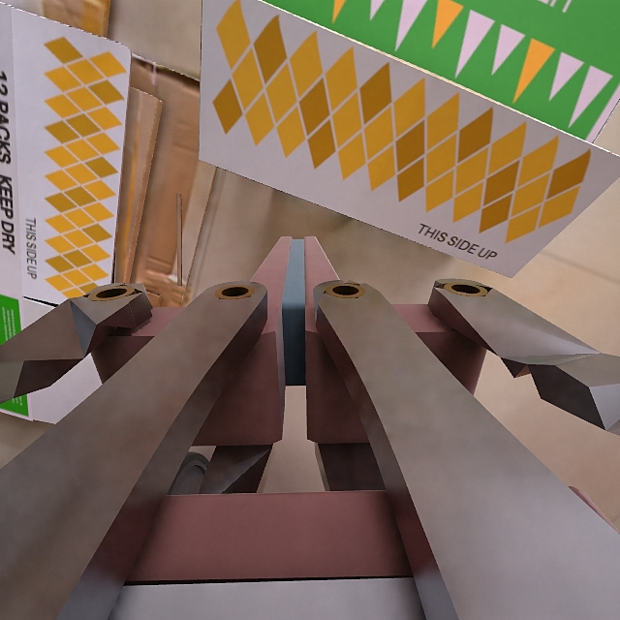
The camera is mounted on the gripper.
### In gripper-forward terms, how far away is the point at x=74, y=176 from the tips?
9.8 inches.

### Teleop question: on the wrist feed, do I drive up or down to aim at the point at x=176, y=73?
Up.

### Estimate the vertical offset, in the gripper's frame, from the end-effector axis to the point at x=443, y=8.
Up by 5.3 inches.

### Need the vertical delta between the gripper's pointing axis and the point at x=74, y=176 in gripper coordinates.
Up by 1.1 inches.

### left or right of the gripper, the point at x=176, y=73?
Left.

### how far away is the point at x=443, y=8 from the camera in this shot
8.1 inches.

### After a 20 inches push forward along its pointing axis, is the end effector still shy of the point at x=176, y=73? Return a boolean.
False

